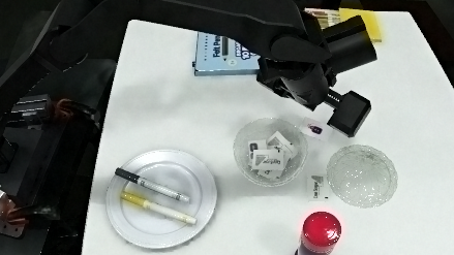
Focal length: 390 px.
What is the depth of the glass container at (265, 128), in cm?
63.4
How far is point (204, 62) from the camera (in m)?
0.82
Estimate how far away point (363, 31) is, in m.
0.46
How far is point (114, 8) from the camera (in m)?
0.39
